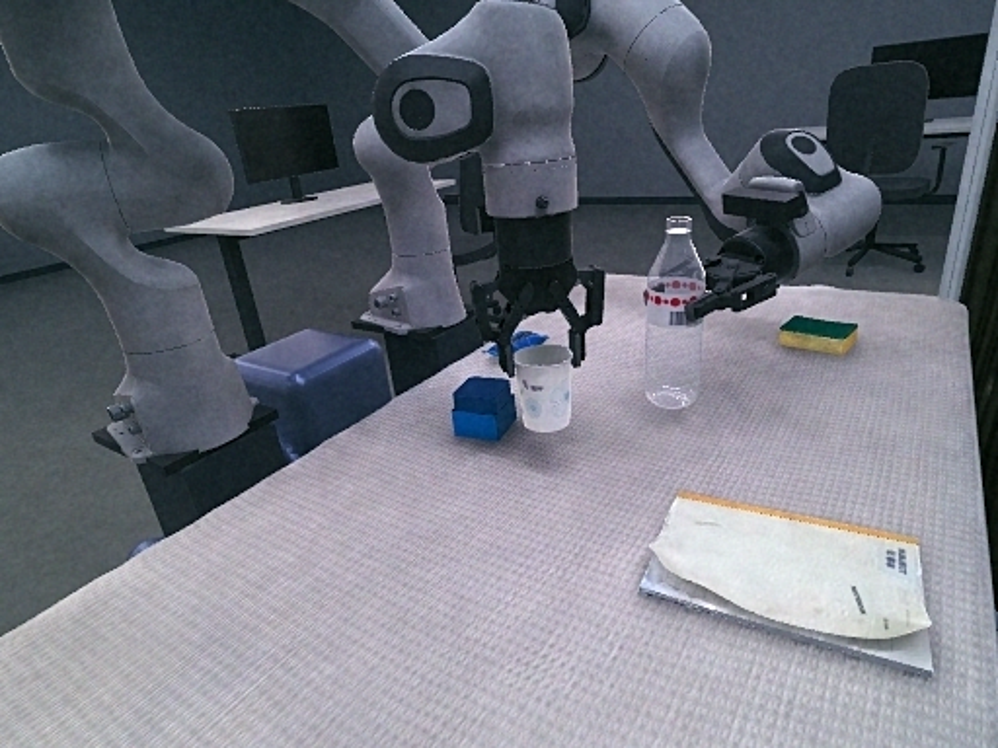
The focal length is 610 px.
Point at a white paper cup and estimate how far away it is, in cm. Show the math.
Pixel: (550, 408)
Opposite edges: (542, 345), (542, 431)
Size in pixels = 431 - 345 = 86 px
Real size ≈ 9.8 cm
Depth = focal length × real size / size in pixels = 610 × 9.8 / 86 = 69.5 cm
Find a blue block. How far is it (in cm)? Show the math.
Pixel: (490, 417)
Opposite edges: (452, 409), (516, 409)
Size in pixels = 516 - 452 = 64 px
Real size ≈ 8.5 cm
Depth = focal length × real size / size in pixels = 610 × 8.5 / 64 = 81.0 cm
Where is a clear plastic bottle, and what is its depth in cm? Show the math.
Pixel: (665, 359)
Opposite edges: (672, 408), (678, 216)
Size in pixels = √((678 - 672)² + (408 - 216)²) = 192 px
Real size ≈ 22.3 cm
Depth = focal length × real size / size in pixels = 610 × 22.3 / 192 = 70.8 cm
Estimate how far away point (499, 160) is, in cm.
54.1
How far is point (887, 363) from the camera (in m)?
0.85
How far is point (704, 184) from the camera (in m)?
0.89
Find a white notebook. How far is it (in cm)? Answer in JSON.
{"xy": [811, 575], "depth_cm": 49.5}
